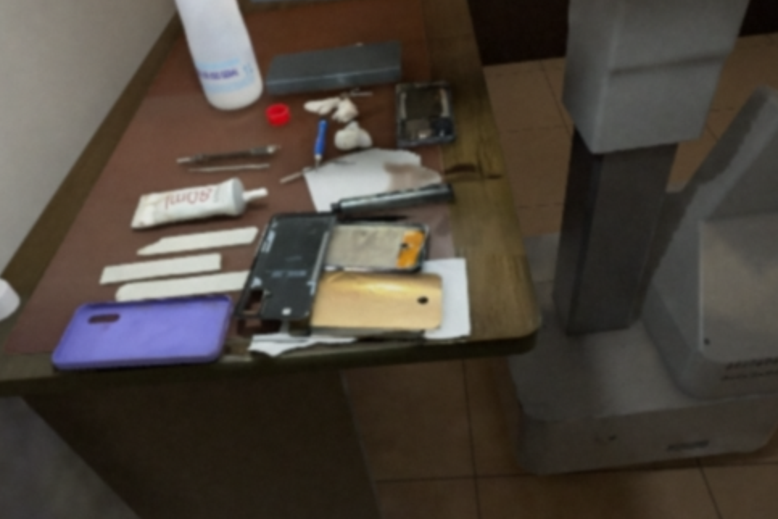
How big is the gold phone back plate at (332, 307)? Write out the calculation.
Actual span ~ 11.8 cm
Opposite edges: (314, 298), (441, 301)
Apparent span = sqrt((441 - 314)**2 + (301 - 298)**2) = 127 px
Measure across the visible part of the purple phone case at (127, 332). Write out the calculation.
Actual span ~ 16.3 cm
Opposite edges: (62, 336), (226, 327)
Apparent span = sqrt((226 - 62)**2 + (336 - 327)**2) = 164 px
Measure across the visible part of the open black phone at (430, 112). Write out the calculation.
Actual span ~ 7.4 cm
Opposite edges: (396, 116), (452, 110)
Apparent span = sqrt((452 - 396)**2 + (116 - 110)**2) = 56 px
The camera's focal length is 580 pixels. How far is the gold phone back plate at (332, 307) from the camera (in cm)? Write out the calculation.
Distance = focal length * actual span / apparent span = 580 * 11.8 / 127 = 53.9 cm
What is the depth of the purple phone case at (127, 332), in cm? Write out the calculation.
Distance = focal length * actual span / apparent span = 580 * 16.3 / 164 = 57.6 cm
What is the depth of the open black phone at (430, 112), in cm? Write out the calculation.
Distance = focal length * actual span / apparent span = 580 * 7.4 / 56 = 76.6 cm
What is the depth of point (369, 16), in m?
1.04
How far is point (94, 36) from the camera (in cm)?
94.0
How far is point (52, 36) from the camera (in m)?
0.83
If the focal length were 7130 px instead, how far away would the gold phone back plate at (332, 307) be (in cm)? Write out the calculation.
Distance = focal length * actual span / apparent span = 7130 * 11.8 / 127 = 662.5 cm
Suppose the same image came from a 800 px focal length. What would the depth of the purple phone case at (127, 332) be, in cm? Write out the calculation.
Distance = focal length * actual span / apparent span = 800 * 16.3 / 164 = 79.5 cm
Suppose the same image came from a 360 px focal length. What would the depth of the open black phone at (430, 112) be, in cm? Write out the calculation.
Distance = focal length * actual span / apparent span = 360 * 7.4 / 56 = 47.6 cm
